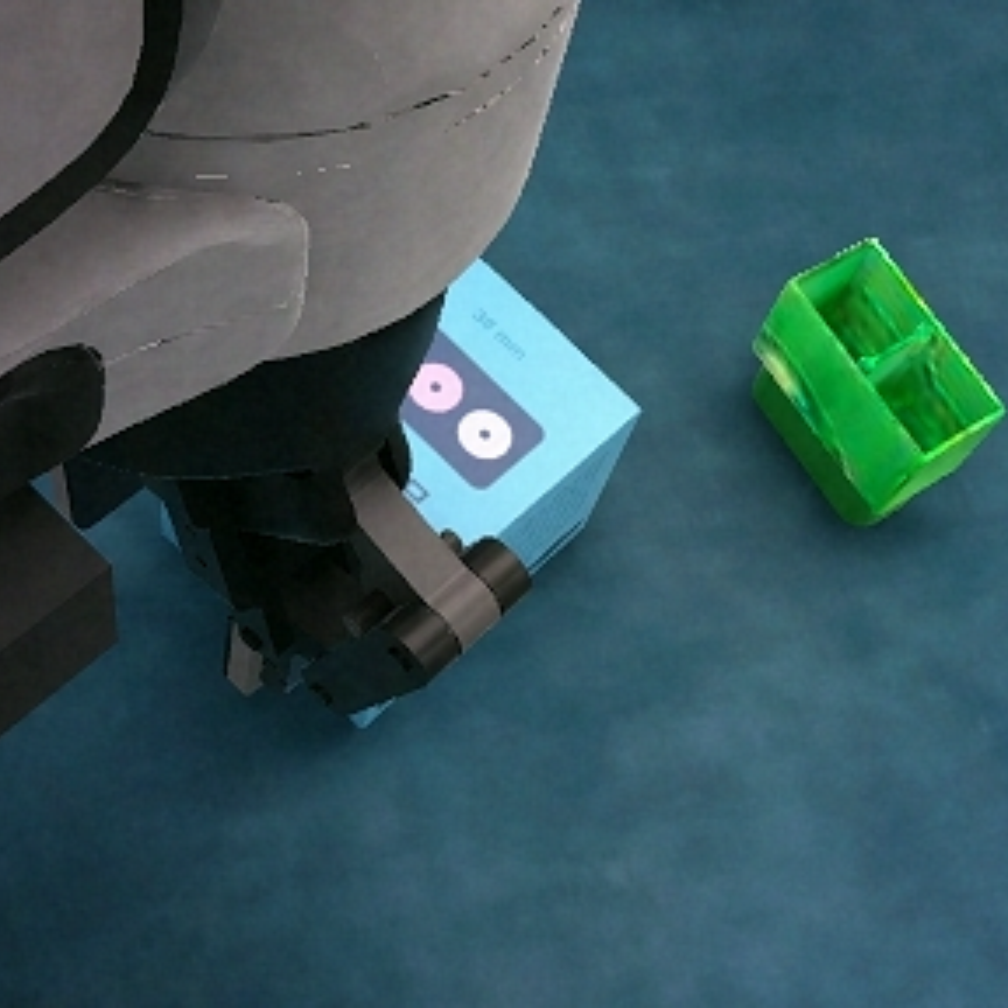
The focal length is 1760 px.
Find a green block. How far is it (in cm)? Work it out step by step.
Pixel: (901, 397)
Edges: (787, 282), (935, 479)
Size in pixels = √((935 - 787)² + (479 - 282)²) = 246 px
Physical size ≈ 6.7 cm
Distance = focal length × physical size / size in pixels = 1760 × 6.7 / 246 = 47.9 cm
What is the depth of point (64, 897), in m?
0.41
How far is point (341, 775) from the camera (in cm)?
44.1
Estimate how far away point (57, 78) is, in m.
0.11
